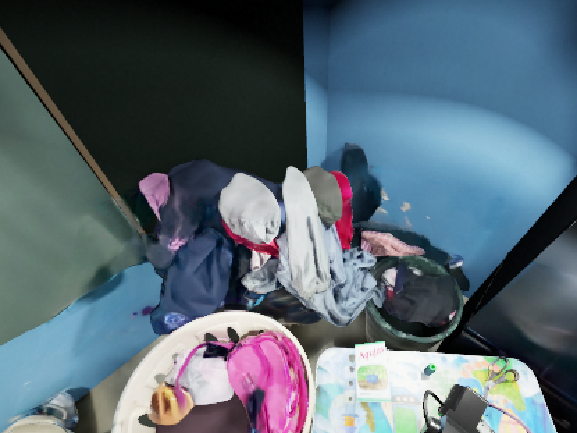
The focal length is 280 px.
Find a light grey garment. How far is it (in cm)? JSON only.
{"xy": [301, 249], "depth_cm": 80.4}
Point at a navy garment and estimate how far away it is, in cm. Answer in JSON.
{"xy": [189, 283], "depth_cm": 77.7}
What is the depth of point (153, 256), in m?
0.801
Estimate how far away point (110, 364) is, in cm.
120.8
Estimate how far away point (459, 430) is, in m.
0.389
